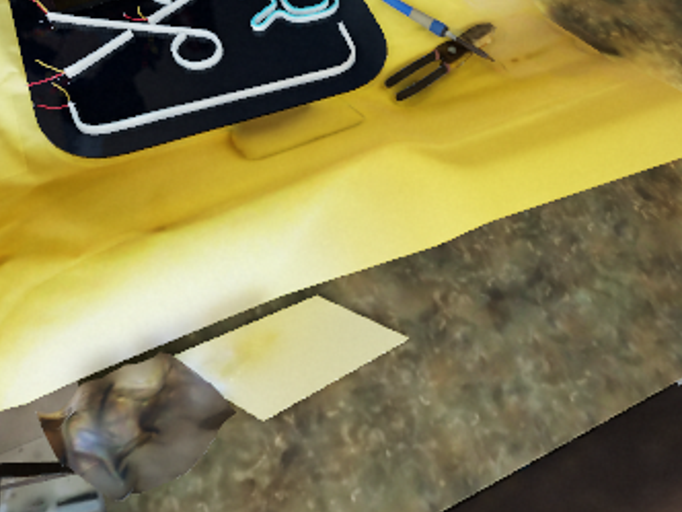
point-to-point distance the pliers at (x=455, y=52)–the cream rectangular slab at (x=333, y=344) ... 49 cm
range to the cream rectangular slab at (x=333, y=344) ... 59 cm
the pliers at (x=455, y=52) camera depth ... 76 cm
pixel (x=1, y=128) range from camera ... 69 cm
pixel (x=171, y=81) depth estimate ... 72 cm
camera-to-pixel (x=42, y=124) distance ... 68 cm
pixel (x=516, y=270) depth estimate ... 64 cm
